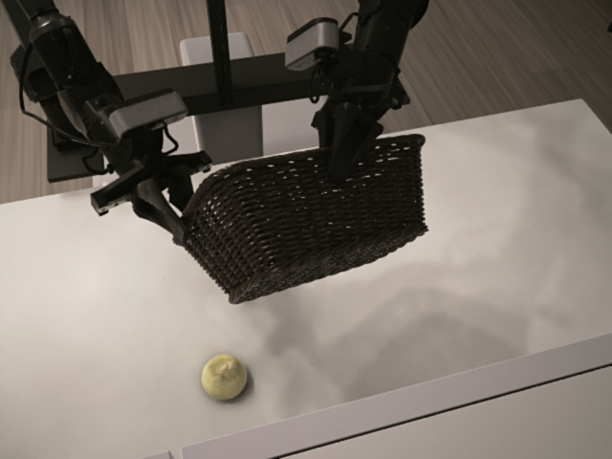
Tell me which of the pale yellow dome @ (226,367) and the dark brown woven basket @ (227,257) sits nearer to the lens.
The dark brown woven basket
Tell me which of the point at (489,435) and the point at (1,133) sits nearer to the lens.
The point at (489,435)
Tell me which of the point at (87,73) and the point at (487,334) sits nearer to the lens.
The point at (87,73)
